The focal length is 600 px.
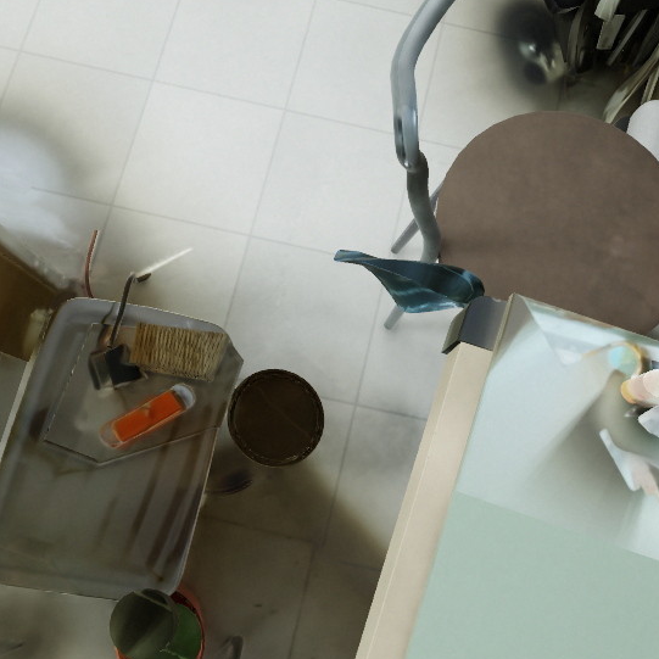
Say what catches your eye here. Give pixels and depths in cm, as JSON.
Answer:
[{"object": "orange cylinder", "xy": [150, 420], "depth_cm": 92.6}, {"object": "small white bottle", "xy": [646, 396], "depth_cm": 38.8}, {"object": "chair", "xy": [606, 194], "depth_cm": 83.0}, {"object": "dark round canister", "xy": [271, 398], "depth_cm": 102.3}, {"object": "plastic storage bin", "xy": [150, 523], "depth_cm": 94.3}]

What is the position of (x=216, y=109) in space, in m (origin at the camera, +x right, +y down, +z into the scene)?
(-0.252, -0.489, 1.349)

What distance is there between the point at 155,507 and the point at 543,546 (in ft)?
2.34

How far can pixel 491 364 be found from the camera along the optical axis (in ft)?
1.38

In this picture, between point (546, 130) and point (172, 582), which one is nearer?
point (546, 130)

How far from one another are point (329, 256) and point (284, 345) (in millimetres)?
216

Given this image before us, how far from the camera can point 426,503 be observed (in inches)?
15.86

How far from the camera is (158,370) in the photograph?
0.97m

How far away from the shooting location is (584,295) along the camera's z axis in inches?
31.36

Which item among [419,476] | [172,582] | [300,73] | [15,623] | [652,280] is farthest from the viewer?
[300,73]

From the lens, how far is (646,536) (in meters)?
0.40

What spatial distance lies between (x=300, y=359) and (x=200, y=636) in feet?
1.77

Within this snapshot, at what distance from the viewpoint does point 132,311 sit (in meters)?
1.01

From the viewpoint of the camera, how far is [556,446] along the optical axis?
1.332 ft

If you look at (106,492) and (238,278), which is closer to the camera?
(106,492)

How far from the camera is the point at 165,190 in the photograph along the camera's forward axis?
1.30 meters

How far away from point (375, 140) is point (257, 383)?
0.65 meters

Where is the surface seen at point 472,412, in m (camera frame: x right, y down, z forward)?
(0.100, 0.058, 0.419)
